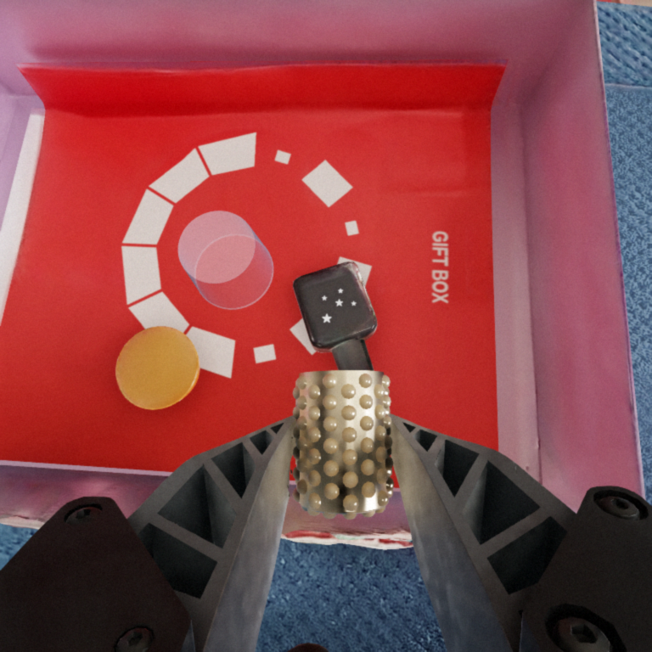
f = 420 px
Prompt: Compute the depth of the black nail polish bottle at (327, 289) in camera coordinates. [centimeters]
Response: 20 centimeters.

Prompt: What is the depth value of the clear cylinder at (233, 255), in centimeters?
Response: 19 centimeters.

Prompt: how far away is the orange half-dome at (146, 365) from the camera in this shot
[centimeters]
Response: 20 centimeters.

